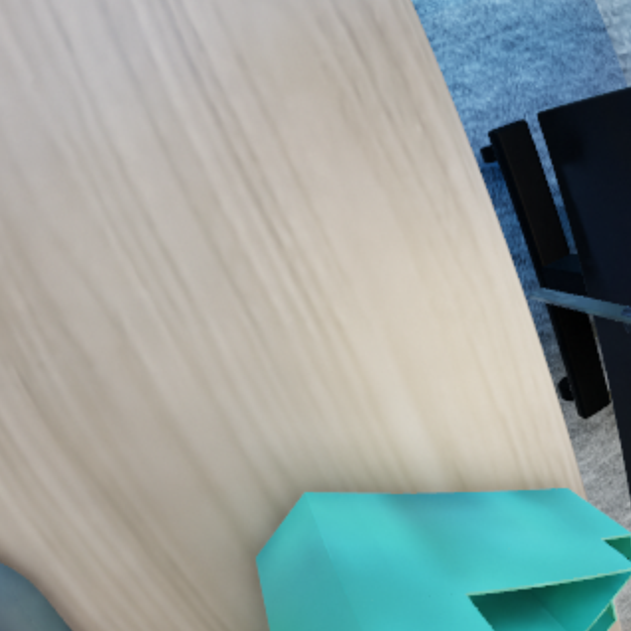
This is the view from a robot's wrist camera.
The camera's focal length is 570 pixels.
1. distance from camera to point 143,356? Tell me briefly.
Maybe 6.6 inches.
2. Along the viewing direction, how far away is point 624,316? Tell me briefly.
13.3 inches or so.
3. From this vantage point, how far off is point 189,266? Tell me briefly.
Maybe 6.5 inches.
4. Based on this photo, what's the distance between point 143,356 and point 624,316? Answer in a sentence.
I'd say 12.1 inches.
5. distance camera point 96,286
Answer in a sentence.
I'd estimate 6.3 inches.
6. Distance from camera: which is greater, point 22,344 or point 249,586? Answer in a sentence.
Point 249,586 is farther.
